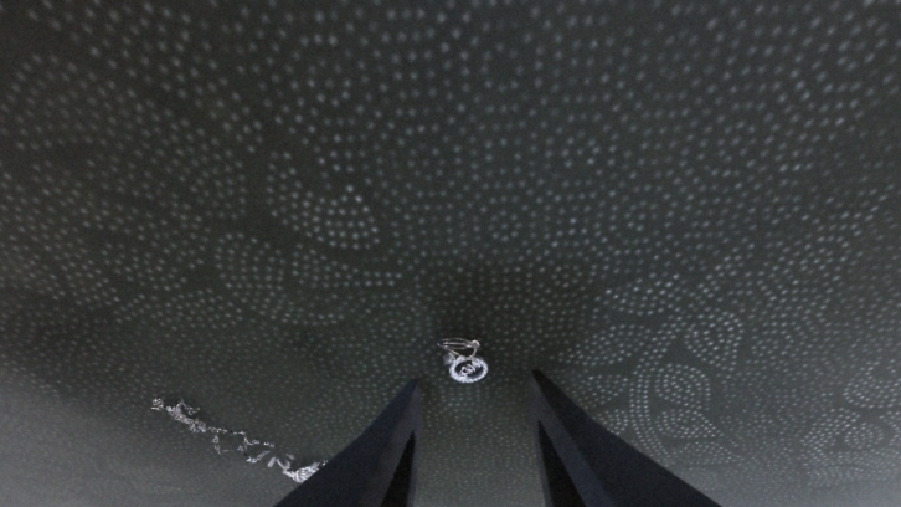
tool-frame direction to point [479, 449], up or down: down
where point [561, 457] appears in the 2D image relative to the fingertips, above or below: below
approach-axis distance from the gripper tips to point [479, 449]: 1.8 cm
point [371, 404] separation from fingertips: 4.4 cm
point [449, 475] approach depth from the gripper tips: 2.2 cm
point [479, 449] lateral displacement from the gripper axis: 0.3 cm right
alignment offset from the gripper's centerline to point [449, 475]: 1.0 cm left and 7.3 cm down
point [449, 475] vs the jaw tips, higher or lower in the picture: lower
